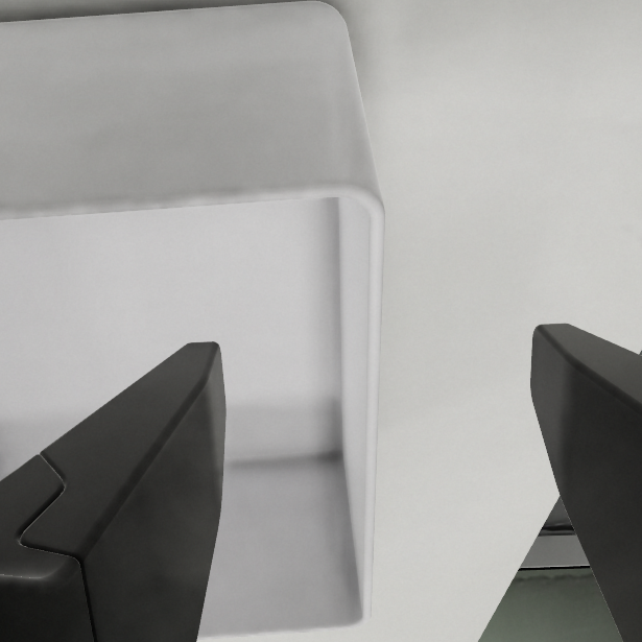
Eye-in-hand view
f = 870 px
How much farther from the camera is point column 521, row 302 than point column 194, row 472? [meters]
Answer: ~0.132 m.
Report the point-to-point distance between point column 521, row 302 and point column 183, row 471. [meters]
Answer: ~0.152 m.
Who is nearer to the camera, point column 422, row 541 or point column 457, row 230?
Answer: Point column 457, row 230.
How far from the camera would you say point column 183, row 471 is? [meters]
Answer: ~0.086 m.
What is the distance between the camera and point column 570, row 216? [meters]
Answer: ~0.200 m.
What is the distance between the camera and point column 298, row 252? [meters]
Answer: ~0.198 m.
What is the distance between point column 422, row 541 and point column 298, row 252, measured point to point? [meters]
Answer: ~0.160 m.
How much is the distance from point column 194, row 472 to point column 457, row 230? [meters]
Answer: ~0.124 m.
